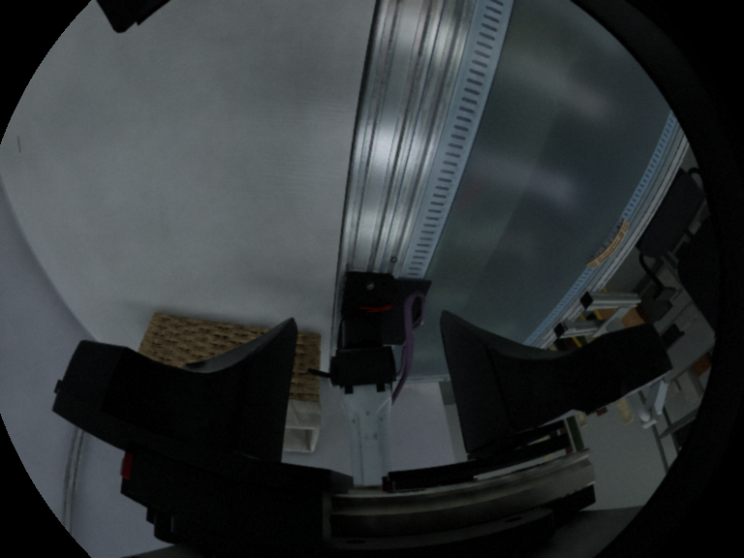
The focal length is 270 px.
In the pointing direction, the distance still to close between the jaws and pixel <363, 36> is 7.8 inches.
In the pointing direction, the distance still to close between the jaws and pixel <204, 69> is 7.5 inches.
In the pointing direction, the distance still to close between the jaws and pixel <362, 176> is 7.9 inches.
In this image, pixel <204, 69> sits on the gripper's left.
